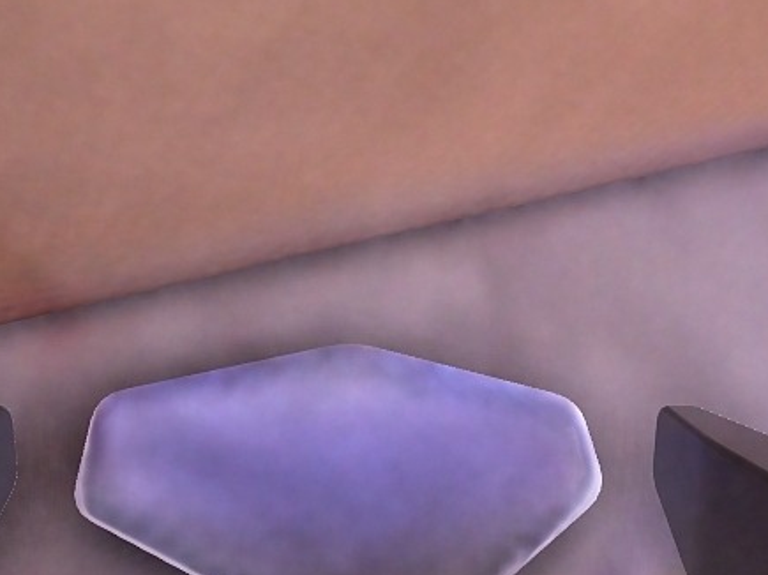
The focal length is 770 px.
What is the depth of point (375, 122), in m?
0.096
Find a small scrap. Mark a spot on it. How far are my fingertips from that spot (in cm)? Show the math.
Where the fingertips would meet: pixel (335, 448), depth: about 9.5 cm
Small scrap: pixel (417, 521), depth: about 9.4 cm
Ahead = object depth - fingertip depth = 9.4 - 9.5 = -0.1 cm
Right of the fingertips: about 1.0 cm
Down from the fingertips: about 0.9 cm
Total distance = sqrt(ahead^2 + right^2 + down^2) = sqrt((-0.1)^2 + 1.0^2 + 0.9^2) = 1.3 cm
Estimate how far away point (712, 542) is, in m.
0.078
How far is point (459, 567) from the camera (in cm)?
9.2
